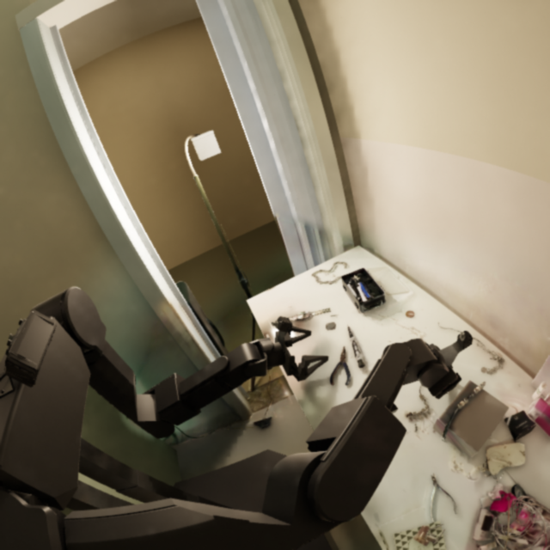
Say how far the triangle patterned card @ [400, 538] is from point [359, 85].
110.2cm
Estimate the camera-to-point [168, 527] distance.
16.9cm
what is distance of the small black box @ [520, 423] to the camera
38.3cm
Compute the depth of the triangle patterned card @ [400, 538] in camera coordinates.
31.9cm
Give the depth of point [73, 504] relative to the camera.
28.2cm
